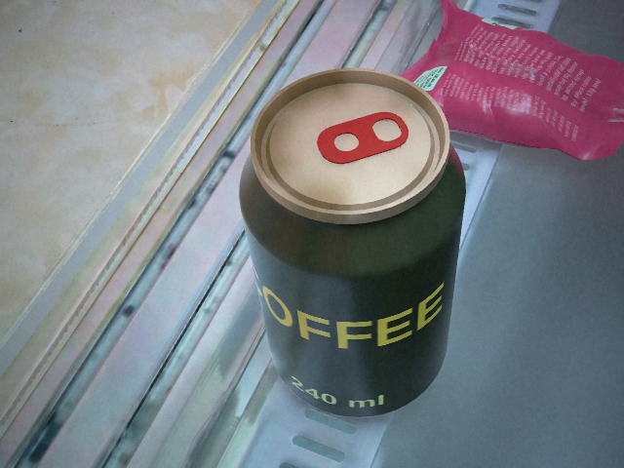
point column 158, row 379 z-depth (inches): 13.1
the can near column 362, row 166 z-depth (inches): 9.0
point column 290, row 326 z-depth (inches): 10.3
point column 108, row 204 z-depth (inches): 15.0
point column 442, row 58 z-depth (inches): 15.7
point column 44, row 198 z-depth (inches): 15.1
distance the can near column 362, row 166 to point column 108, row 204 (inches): 7.2
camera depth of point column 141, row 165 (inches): 15.6
